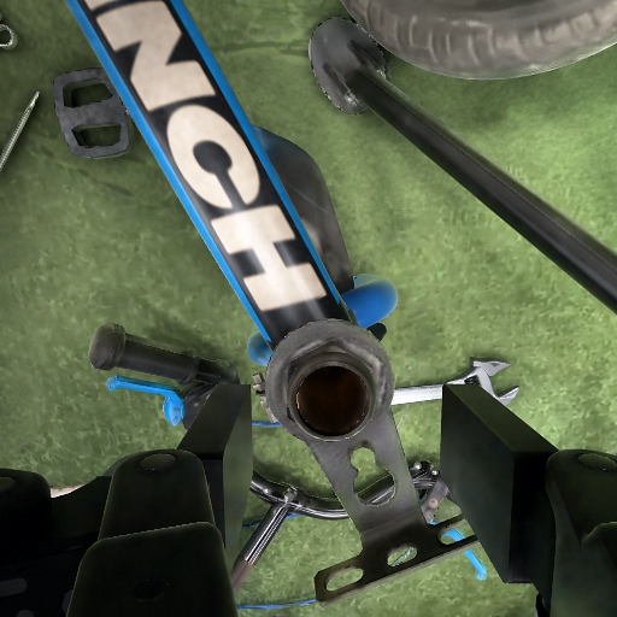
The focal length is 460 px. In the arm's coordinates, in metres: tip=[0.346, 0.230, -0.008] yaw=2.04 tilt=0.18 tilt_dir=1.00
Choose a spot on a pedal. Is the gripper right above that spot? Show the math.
Pedal: pixel (80, 118)
Where the gripper would land: (325, 364)
Offset right in the image: about -0.183 m
Offset up in the image: about 0.107 m
Image right, in the arm's axes = (cos(yaw), sin(yaw)) = (cos(2.04), sin(2.04)) = (-0.452, 0.892)
Image up, in the arm's axes = (-sin(yaw), cos(yaw)) = (-0.892, -0.452)
Move = offset right * image right + offset up * image up = -0.183 * (-0.452, 0.892) + 0.107 * (-0.892, -0.452) = (-0.013, -0.212) m
Goal = tip + move = (0.346, 0.230) + (-0.013, -0.212) = (0.333, 0.018) m
Length of the move = sqrt((-0.013)^2 + (-0.212)^2) = 0.212 m
Lined up (within 0.02 m)? 0.212 >= 0.02, so no
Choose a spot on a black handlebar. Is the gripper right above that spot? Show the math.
Black handlebar: pixel (111, 347)
Where the gripper would land: (325, 364)
Offset right in the image: about -0.148 m
Offset up in the image: about -0.080 m (measured parallel to the ground, though from here the point appears above the landing spot)
Image right, in the arm's axes = (cos(yaw), sin(yaw)) = (cos(2.04), sin(2.04)) = (-0.452, 0.892)
Image up, in the arm's axes = (-sin(yaw), cos(yaw)) = (-0.892, -0.452)
Move = offset right * image right + offset up * image up = -0.148 * (-0.452, 0.892) + (-0.080) * (-0.892, -0.452) = (0.138, -0.096) m
Goal = tip + move = (0.346, 0.230) + (0.138, -0.096) = (0.484, 0.134) m
Length of the move = sqrt(0.138^2 + (-0.096)^2) = 0.168 m
Lined up (within 0.02 m)? 0.168 >= 0.02, so no
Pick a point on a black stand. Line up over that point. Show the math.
Black stand: pixel (346, 76)
Where the gripper would land: (325, 364)
Offset right in the image: about 0.063 m
Offset up in the image: about 0.149 m
Image right, in the arm's axes = (cos(yaw), sin(yaw)) = (cos(2.04), sin(2.04)) = (-0.452, 0.892)
Image up, in the arm's axes = (-sin(yaw), cos(yaw)) = (-0.892, -0.452)
Move = offset right * image right + offset up * image up = 0.063 * (-0.452, 0.892) + 0.149 * (-0.892, -0.452) = (-0.161, -0.011) m
Goal = tip + move = (0.346, 0.230) + (-0.161, -0.011) = (0.185, 0.219) m
Length of the move = sqrt((-0.161)^2 + (-0.011)^2) = 0.161 m
Lined up already (within 0.02 m)? 0.161 >= 0.02, so no
